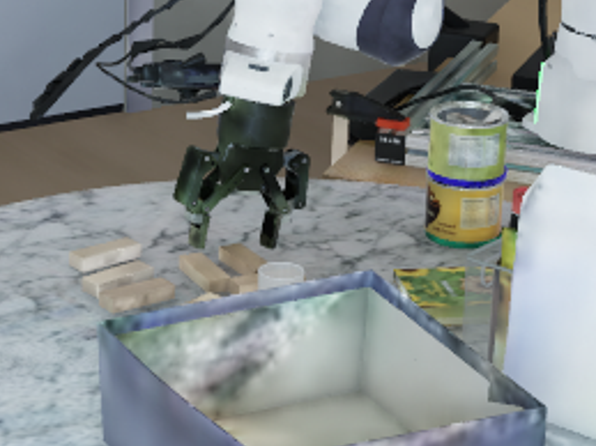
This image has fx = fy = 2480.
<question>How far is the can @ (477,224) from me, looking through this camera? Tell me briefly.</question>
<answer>265 cm from the camera.</answer>
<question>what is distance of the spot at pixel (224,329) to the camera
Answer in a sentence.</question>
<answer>It's 221 cm away.</answer>
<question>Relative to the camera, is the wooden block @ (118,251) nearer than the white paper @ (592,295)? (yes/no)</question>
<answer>No</answer>
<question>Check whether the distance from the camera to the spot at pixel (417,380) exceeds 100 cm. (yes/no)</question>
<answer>Yes</answer>
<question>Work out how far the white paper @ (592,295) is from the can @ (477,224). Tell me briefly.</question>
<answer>Close to 46 cm.</answer>
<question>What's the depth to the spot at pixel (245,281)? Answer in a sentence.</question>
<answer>The depth is 251 cm.</answer>
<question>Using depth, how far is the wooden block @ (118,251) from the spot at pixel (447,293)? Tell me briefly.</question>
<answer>Just about 35 cm.</answer>
